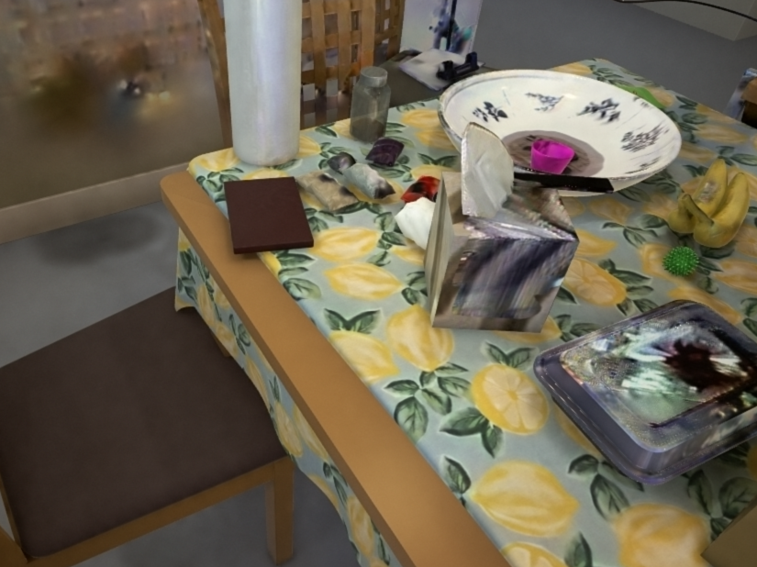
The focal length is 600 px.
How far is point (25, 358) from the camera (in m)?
1.012
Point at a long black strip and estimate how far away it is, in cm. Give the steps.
Pixel: (592, 186)
Edges: (514, 178), (612, 186)
Apparent span = √((612 - 514)² + (186 - 178)²) = 98 px
Actual span ≈ 10.5 cm
Depth = focal length · actual span / apparent span = 600 · 10.5 / 98 = 64.3 cm
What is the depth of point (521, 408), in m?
0.578
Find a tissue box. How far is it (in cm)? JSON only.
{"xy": [495, 240], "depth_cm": 57.0}
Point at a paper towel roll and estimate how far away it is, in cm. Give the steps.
Pixel: (261, 82)
Edges: (227, 59), (300, 59)
Apparent span = 300 - 227 = 73 px
Actual span ≈ 9.8 cm
Depth = focal length · actual span / apparent span = 600 · 9.8 / 73 = 80.5 cm
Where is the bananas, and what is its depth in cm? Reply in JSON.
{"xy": [715, 208], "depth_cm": 80.2}
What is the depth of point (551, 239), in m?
0.568
